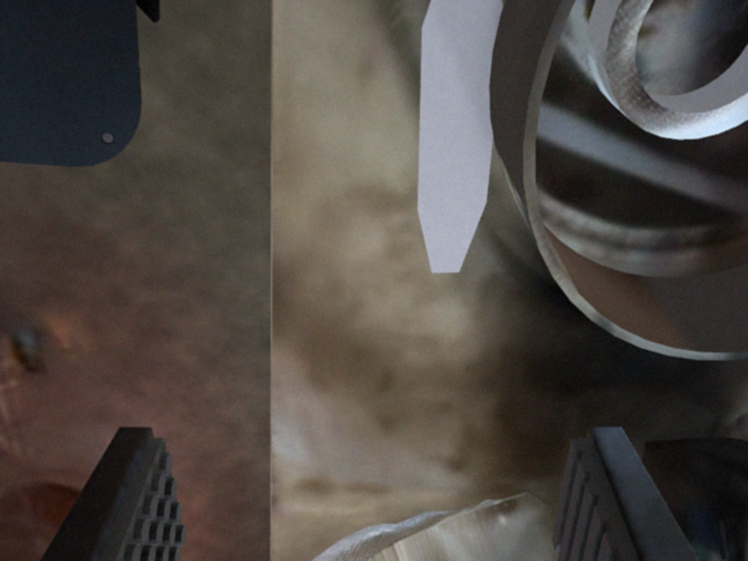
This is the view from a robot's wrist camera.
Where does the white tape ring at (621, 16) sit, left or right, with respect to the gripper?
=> right
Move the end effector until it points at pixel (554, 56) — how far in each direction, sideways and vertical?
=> 4.3 cm right, 4.6 cm up
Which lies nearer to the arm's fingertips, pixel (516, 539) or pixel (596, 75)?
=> pixel (596, 75)
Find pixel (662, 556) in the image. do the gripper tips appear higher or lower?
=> higher
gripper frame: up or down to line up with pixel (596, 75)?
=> up
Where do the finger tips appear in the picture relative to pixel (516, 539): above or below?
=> above
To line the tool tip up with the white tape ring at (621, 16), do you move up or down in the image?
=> up
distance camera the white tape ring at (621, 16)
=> 13.7 cm
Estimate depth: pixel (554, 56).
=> 16.0 cm
